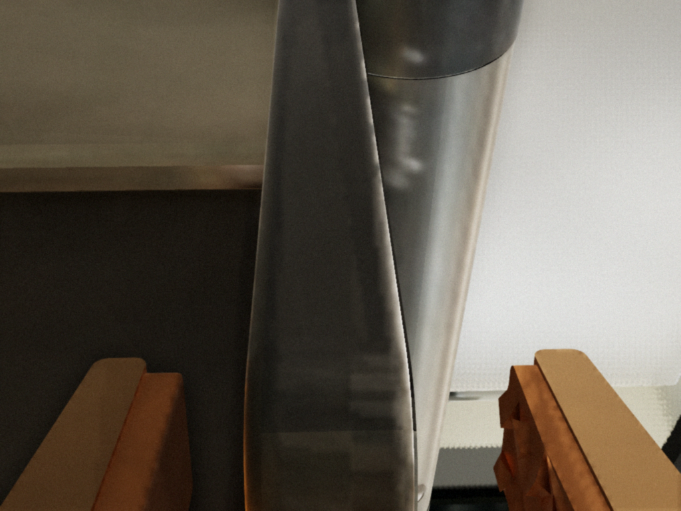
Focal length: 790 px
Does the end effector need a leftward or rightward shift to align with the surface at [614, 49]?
Right.
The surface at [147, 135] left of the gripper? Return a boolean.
True
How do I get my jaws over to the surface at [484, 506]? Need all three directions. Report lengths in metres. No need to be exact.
0.09 m to the right, 0.27 m down, 0.31 m forward.
